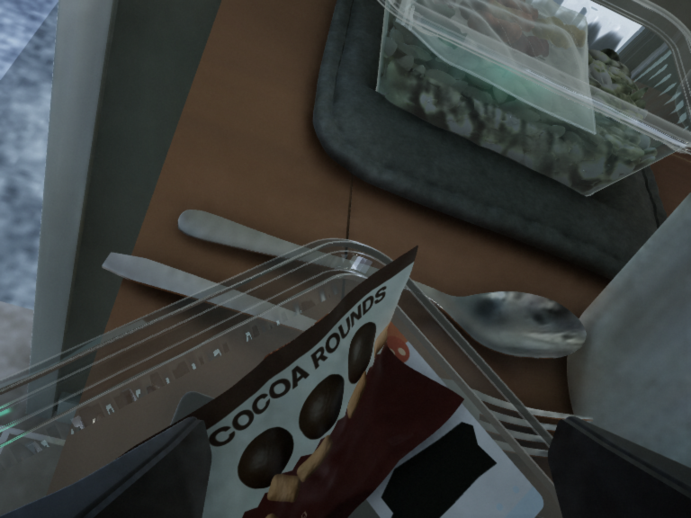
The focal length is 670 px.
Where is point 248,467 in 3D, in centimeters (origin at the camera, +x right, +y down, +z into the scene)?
(-2.1, 4.4, 14.2)

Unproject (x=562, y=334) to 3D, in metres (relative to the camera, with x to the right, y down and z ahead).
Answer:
(0.090, 0.032, 0.278)

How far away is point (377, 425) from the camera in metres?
0.19

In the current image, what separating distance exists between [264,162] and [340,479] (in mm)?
159

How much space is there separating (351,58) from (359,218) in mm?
107

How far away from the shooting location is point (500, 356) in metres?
0.28

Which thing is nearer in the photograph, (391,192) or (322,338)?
(322,338)

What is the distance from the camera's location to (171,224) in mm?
255

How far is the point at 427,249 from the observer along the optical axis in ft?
0.99

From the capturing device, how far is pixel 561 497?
111 millimetres

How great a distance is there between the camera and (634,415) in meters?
0.24

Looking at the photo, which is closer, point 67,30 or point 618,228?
point 618,228

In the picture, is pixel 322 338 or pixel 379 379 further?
pixel 379 379

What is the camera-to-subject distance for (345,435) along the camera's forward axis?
0.17 metres

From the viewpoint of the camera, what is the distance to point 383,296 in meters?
0.18

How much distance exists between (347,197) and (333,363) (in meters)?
0.15

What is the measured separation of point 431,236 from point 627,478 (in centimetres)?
22.5
